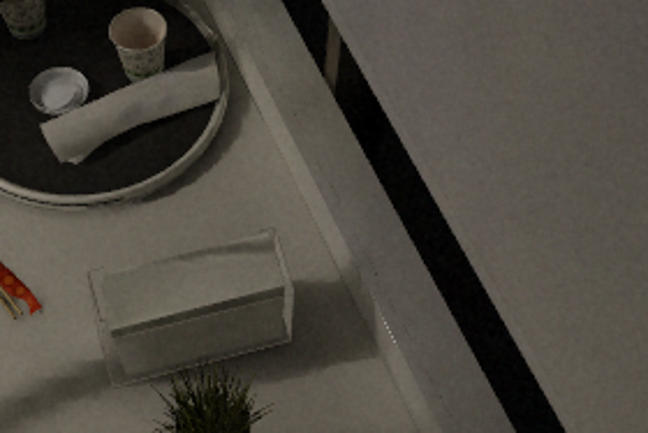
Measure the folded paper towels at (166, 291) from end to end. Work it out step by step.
Real size: about 23.4 cm
Edges: (104, 307), (279, 263)
Size in the image = sqrt((279 - 104)^2 + (307 - 263)^2) = 180 px
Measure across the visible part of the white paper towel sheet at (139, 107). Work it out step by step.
Real size: about 28.8 cm
Edges: (50, 147), (217, 73)
Size in the image = sqrt((217 - 50)^2 + (147 - 73)^2) = 183 px
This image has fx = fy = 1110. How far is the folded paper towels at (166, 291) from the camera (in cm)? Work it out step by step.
Depth = focal length * real size / size in the image = 1110 * 23.4 / 180 = 144.3 cm
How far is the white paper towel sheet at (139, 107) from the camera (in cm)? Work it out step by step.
Depth = focal length * real size / size in the image = 1110 * 28.8 / 183 = 174.7 cm
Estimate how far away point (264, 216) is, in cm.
175.3
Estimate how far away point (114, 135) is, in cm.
175.4
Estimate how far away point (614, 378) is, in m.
1.136
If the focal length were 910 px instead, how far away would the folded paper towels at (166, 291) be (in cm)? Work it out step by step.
Depth = focal length * real size / size in the image = 910 * 23.4 / 180 = 118.3 cm
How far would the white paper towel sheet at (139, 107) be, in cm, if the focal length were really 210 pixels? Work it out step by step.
Depth = focal length * real size / size in the image = 210 * 28.8 / 183 = 33.0 cm
